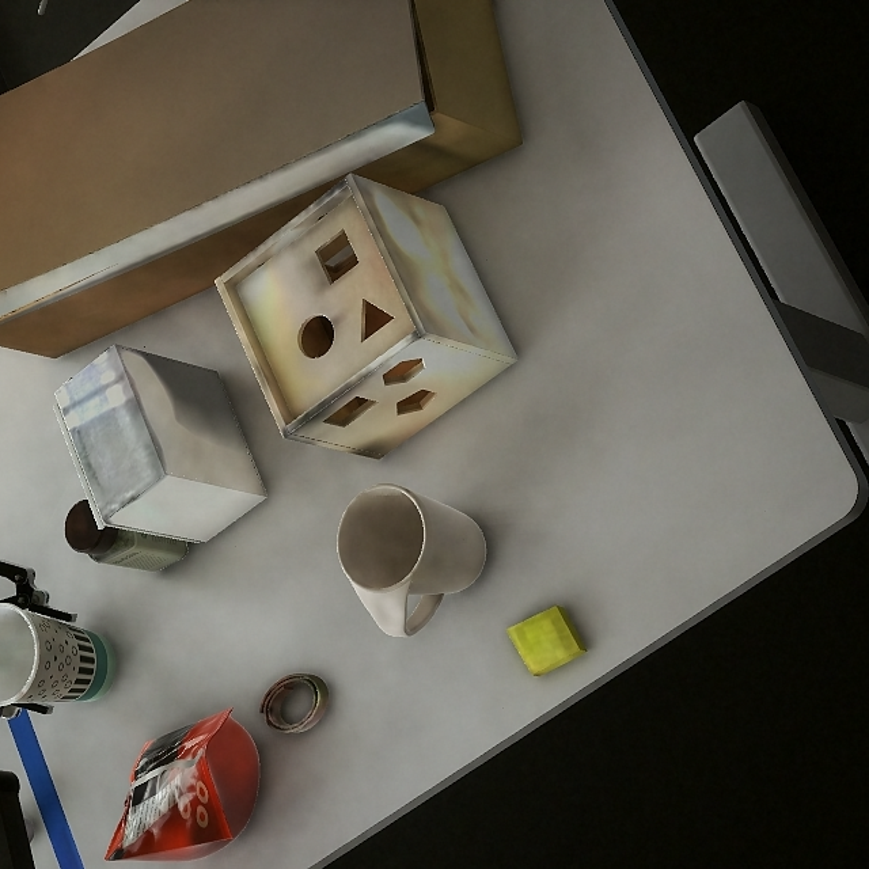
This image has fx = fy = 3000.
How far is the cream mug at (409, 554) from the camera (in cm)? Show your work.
Actual size ≈ 10.5 cm
Endpoints: (356, 495), (445, 594)
Size in pixels = √((445 - 356)² + (594 - 495)²) = 133 px
Depth = focal length × actual size / size in pixels = 3000 × 10.5 / 133 = 236.8 cm
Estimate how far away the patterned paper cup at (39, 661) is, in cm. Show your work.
Actual size ≈ 7.1 cm
Endpoints: (39, 615), (39, 701)
Size in pixels = 701 - 615 = 86 px
Depth = focal length × actual size / size in pixels = 3000 × 7.1 / 86 = 247.7 cm
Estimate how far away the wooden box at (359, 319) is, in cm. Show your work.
Actual size ≈ 20.1 cm
Endpoints: (262, 389), (463, 245)
Size in pixels = √((463 - 262)² + (389 - 245)²) = 247 px
Depth = focal length × actual size / size in pixels = 3000 × 20.1 / 247 = 244.1 cm
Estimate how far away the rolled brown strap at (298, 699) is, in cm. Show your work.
Actual size ≈ 5.8 cm
Endpoints: (270, 727), (320, 678)
Size in pixels = √((320 - 270)² + (727 - 678)²) = 70 px
Depth = focal length × actual size / size in pixels = 3000 × 5.8 / 70 = 248.6 cm
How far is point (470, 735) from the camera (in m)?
2.299
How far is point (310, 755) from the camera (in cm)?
238.9
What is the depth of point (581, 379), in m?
2.285
